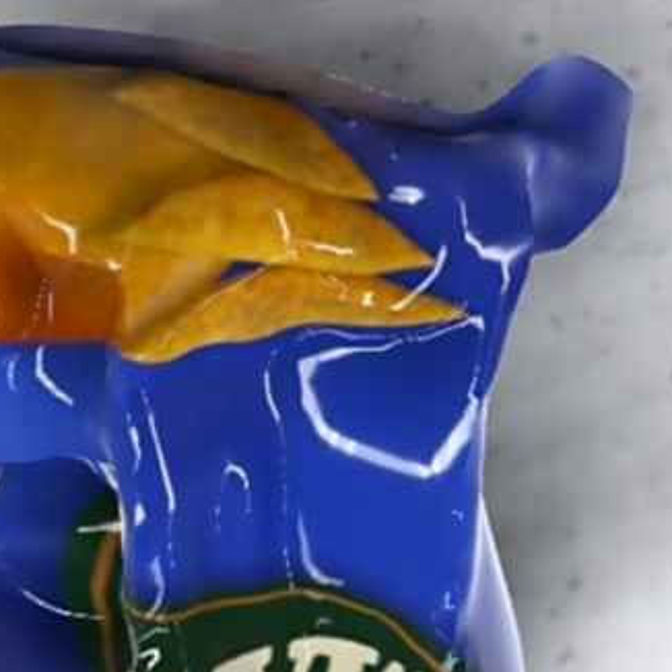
The depth of the blue chip bag seen at (x=332, y=283) is 168 millimetres.
The camera sees the surface at (x=9, y=644) at a depth of 196 millimetres.
The actual distance between the surface at (x=209, y=93) and the blue chip bag seen at (x=332, y=283) is close to 24 millimetres.
Given the surface at (x=301, y=372) and the surface at (x=619, y=495), the farther one from the lens is the surface at (x=619, y=495).
